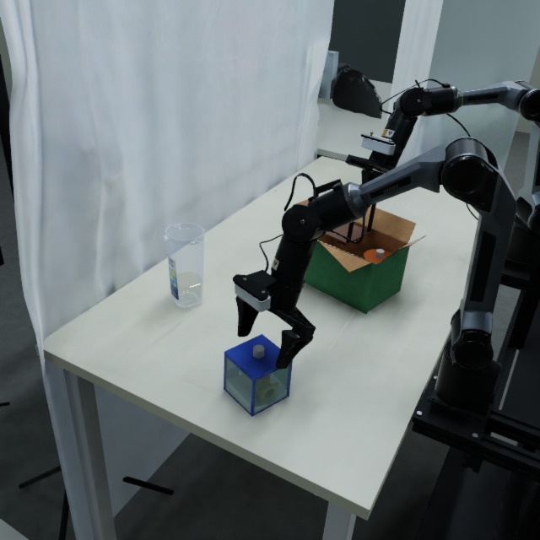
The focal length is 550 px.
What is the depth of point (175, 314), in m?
1.18
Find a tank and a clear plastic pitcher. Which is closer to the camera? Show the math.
Tank: at (256, 391), depth ≈ 91.3 cm
Clear plastic pitcher: at (190, 244), depth ≈ 111.2 cm
Depths: 91.3 < 111.2
Closer: tank
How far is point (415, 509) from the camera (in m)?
1.66
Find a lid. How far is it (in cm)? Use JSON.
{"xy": [255, 360], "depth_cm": 93.0}
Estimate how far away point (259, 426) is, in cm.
92.1
